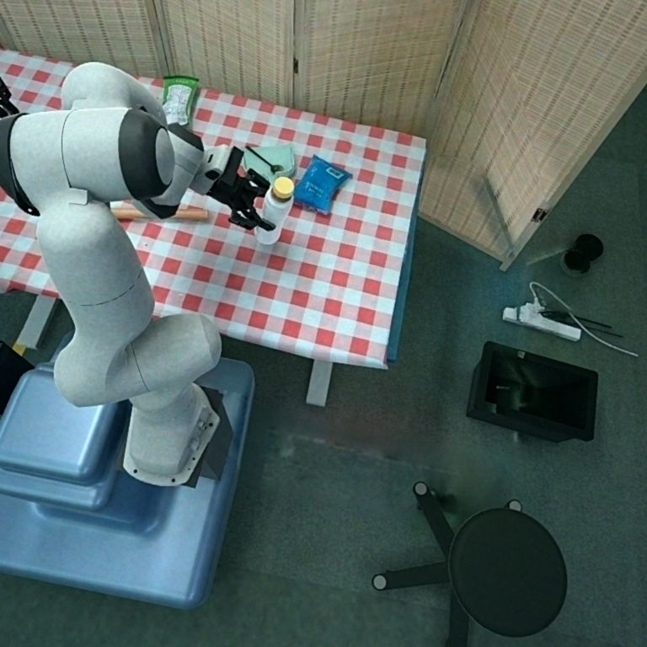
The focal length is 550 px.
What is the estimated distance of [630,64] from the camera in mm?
1375

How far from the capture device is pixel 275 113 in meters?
1.541

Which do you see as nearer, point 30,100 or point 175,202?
point 175,202

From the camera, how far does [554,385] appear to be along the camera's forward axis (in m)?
2.006

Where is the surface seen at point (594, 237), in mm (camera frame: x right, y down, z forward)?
(1146, -366, 2320)

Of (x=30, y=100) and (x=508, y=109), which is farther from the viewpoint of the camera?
(x=508, y=109)

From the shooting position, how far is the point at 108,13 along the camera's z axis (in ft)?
5.237

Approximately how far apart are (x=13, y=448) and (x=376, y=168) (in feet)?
3.575

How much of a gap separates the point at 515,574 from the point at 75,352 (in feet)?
3.824

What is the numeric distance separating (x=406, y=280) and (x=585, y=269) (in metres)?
1.263

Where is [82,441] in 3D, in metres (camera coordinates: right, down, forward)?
(-0.491, 0.241, 1.116)

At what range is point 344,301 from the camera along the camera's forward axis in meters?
1.320

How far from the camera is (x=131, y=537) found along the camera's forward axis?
4.837 feet

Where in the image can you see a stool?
(484, 563)

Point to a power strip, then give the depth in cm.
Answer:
(537, 323), 214.5 cm

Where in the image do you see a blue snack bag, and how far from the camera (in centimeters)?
(312,190), 139.2 centimeters

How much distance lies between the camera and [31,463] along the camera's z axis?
1.097 metres

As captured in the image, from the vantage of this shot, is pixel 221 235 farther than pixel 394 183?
No

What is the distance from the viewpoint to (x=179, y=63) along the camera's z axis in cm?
172.7

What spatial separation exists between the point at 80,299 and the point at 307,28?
3.403 feet

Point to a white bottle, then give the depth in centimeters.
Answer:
[279,208], 117.4 centimeters
